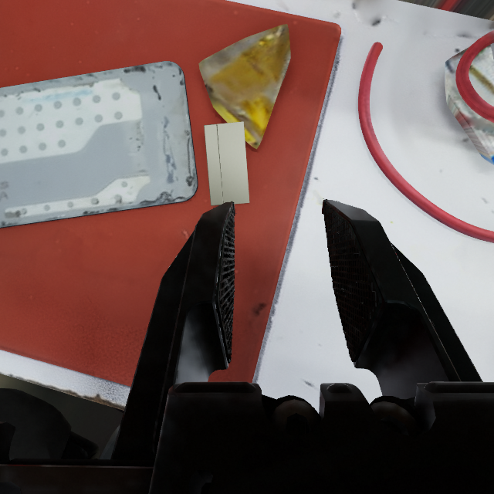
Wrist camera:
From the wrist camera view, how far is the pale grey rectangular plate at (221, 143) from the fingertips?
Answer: 57 millimeters, roughly.
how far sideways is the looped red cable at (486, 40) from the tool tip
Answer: Maybe 95 millimeters to the right.
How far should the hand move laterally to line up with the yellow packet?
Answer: Around 8 millimeters to the left.
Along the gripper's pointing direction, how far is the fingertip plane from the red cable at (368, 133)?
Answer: 56 millimeters or so.
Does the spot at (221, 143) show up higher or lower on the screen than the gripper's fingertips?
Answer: In the image, the spot at (221, 143) appears higher than the gripper's fingertips.
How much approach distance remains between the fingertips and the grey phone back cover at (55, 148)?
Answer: The grey phone back cover: 57 millimeters.
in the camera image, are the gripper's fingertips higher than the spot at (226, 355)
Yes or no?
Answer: Yes.
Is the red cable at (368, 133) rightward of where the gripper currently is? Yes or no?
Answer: Yes
